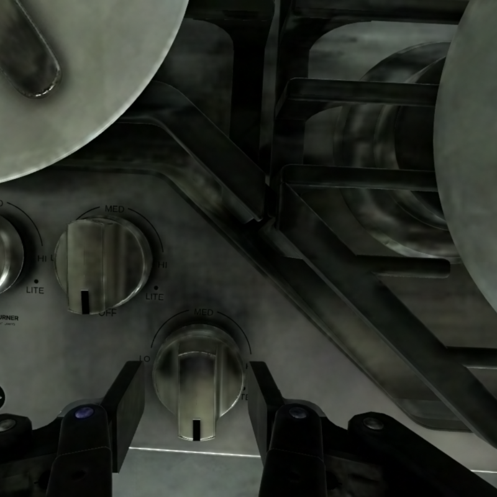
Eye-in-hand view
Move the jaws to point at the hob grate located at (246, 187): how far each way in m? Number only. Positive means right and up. 0.021, 0.080
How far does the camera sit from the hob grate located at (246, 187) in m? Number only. 0.140
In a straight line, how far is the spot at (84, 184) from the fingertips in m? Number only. 0.108
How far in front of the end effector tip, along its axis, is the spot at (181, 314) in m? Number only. 0.032
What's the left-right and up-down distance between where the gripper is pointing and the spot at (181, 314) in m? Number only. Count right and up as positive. -0.008, 0.019
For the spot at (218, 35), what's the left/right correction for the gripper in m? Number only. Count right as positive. 0.012
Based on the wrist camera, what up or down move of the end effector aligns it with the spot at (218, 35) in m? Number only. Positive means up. 0.177
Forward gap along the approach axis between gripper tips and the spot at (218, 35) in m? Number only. 0.077
